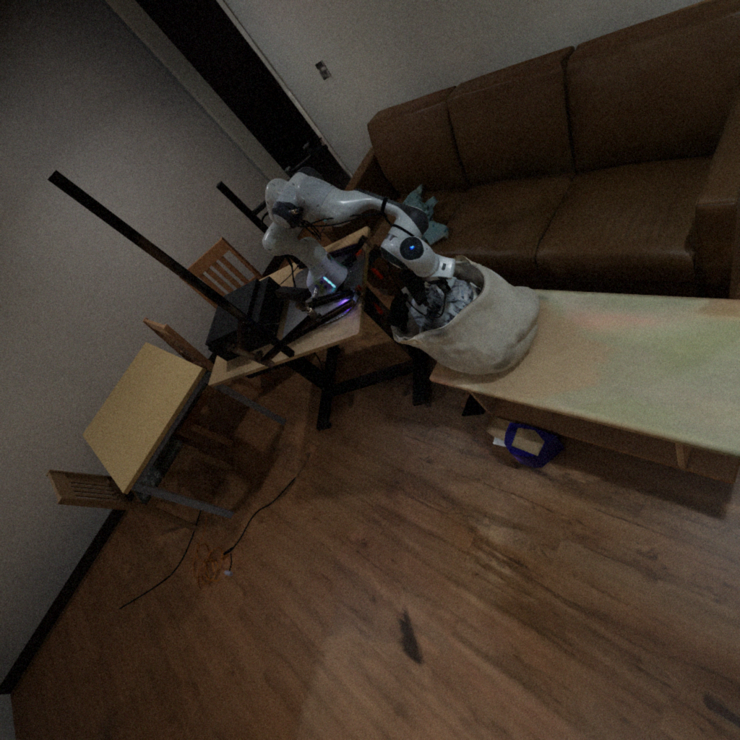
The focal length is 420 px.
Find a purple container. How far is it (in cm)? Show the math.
Location: (511, 434)
Edge pixels: (516, 459), (529, 425)
Span in pixels = sqrt((529 - 516)^2 + (459 - 425)^2) = 36 px
True span: about 16.1 cm
Depth = focal length * true span / span in pixels = 420 * 16.1 / 36 = 187.8 cm
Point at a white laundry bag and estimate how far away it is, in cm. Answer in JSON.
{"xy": [491, 346], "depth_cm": 145.8}
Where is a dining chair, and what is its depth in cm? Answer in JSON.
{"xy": [218, 248], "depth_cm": 291.2}
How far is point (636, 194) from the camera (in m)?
1.662
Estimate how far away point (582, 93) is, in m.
1.714
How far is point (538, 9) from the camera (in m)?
1.685
